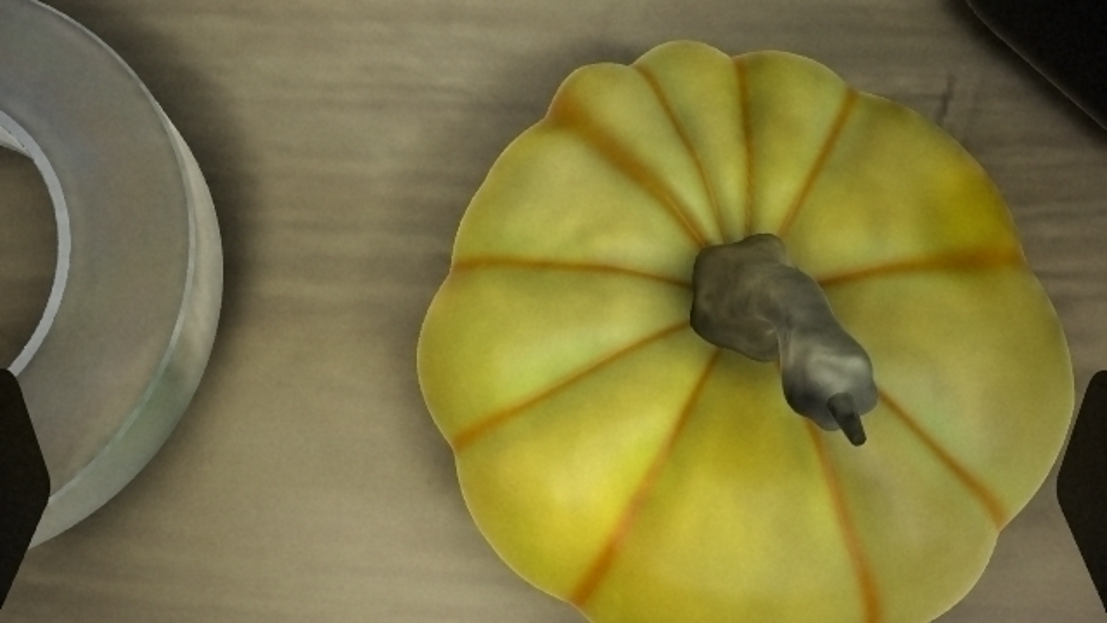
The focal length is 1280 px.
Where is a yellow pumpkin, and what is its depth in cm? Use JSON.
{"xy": [651, 371], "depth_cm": 23.4}
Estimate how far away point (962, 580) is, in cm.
24.1
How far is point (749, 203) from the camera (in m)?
0.245
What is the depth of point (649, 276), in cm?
24.0
